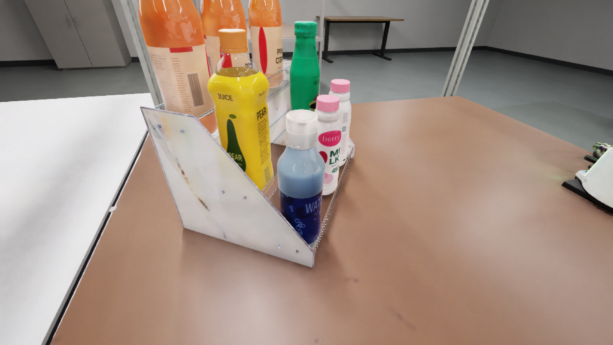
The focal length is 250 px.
Prompt: Point <397, 296> nearer to the lens than the green bottle @ <310, 75>? Return a boolean.
Response: true

Prompt: I need to know if point <579, 252> is closer than 30 centimetres to the camera. Return a boolean.
Response: false

Prompt: What distance separates point <437, 339> from the camera in centimetres?
Response: 31.0

Prompt: How much distance separates the camera from point <480, 233> in centimetres?
Response: 45.2

Prompt: Could you estimate how far point <228, 23> is from the camera in centimetres?
Response: 34.8

Prompt: Can you tell how far point <240, 308> is from the camera in centimetres?
Response: 33.5

Prompt: Using depth, how far is point <240, 308> from the green bottle @ <310, 75> in centimetres?
Response: 42.1

